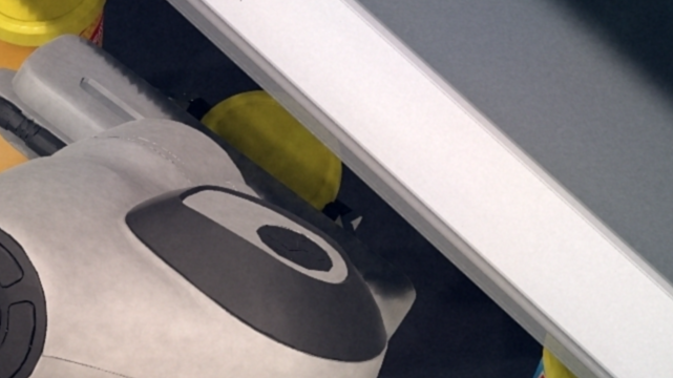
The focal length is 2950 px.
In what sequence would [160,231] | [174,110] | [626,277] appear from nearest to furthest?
[626,277] < [160,231] < [174,110]

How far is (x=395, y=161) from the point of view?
1.064m

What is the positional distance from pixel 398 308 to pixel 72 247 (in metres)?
0.220

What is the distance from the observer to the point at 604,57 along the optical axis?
3.535 feet

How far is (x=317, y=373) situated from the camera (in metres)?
1.105

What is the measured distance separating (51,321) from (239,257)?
76 mm

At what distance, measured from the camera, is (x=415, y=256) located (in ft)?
5.182

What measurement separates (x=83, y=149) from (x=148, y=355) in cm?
13.3

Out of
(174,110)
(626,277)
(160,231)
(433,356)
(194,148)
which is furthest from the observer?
(433,356)

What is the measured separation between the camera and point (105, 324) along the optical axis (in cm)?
109.6

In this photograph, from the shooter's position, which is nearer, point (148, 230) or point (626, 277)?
point (626, 277)

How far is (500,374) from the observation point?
1556 mm

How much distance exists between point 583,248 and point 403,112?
82mm

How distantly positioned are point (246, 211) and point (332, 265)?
0.040 meters

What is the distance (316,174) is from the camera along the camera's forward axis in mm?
1353

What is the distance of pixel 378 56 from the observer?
1060 millimetres

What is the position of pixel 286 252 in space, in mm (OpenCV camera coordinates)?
(-19, 24, 1126)

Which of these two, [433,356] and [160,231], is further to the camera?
[433,356]

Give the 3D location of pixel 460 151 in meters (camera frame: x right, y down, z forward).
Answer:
(0.044, -0.013, 1.052)

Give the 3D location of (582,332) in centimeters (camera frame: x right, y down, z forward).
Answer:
(8.7, 5.1, 104.4)

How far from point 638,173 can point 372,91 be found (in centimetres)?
10.0

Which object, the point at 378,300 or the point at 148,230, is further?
the point at 378,300

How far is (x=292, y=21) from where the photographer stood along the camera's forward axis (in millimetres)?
1072
